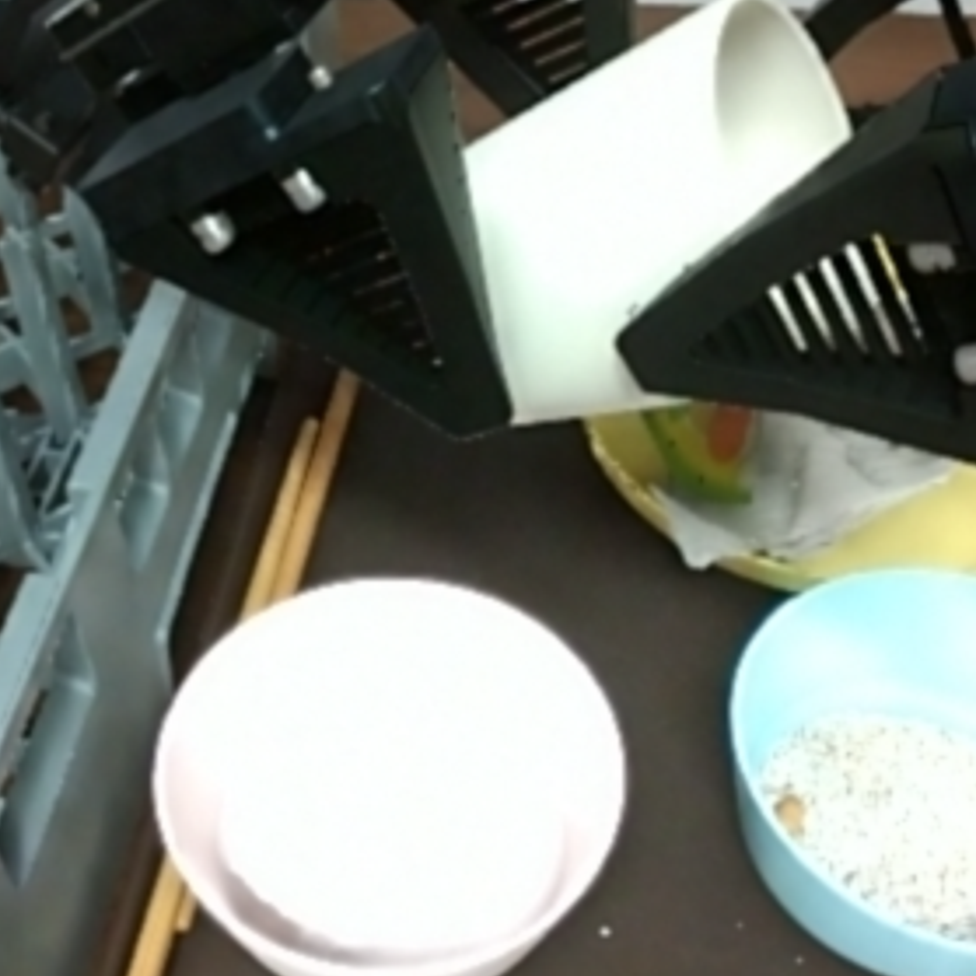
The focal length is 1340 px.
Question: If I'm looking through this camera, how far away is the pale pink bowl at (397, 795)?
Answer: It's 38.8 cm away.

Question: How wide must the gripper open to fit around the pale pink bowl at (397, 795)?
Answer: Maybe 11.8 cm.

